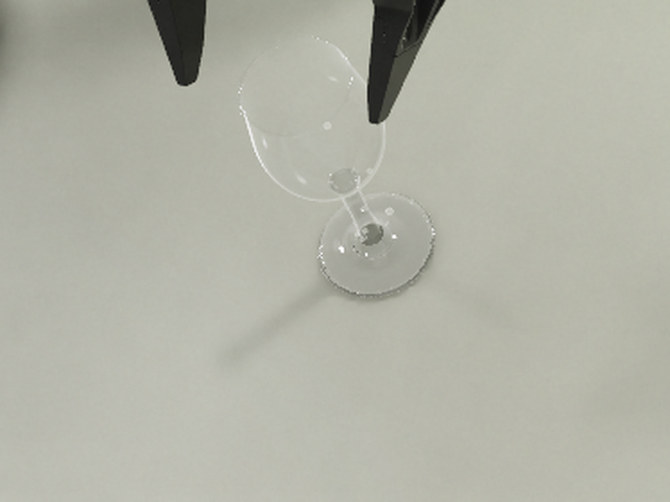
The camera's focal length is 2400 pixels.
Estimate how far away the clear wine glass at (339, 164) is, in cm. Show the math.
Real size ≈ 4.7 cm
Opposite edges: (286, 191), (385, 142)
Apparent size = √((385 − 286)² + (191 − 142)²) = 110 px
Depth = focal length × real size / apparent size = 2400 × 4.7 / 110 = 102.5 cm
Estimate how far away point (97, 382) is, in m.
1.125
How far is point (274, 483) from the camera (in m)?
1.065
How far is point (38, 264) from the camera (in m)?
1.174
